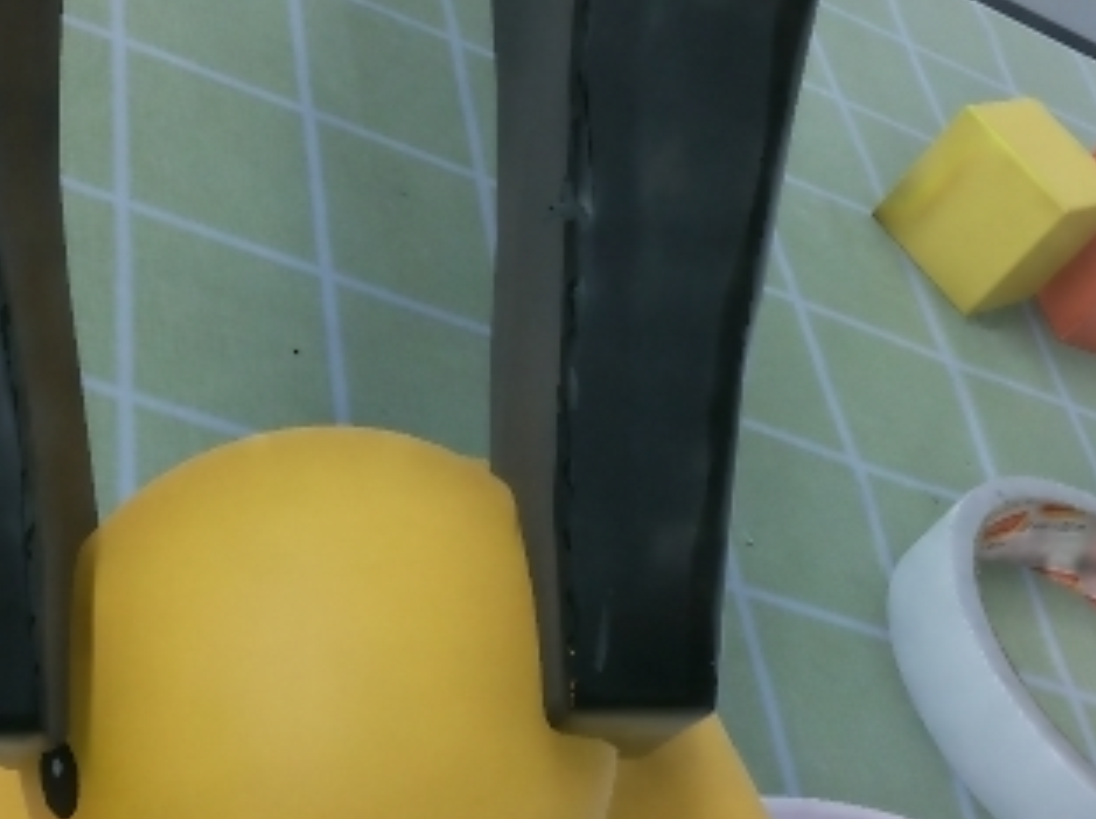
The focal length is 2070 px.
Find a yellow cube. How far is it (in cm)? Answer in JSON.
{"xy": [1038, 183], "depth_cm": 45.7}
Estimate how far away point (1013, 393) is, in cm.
46.4
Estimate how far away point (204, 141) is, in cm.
37.5
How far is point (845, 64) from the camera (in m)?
0.538
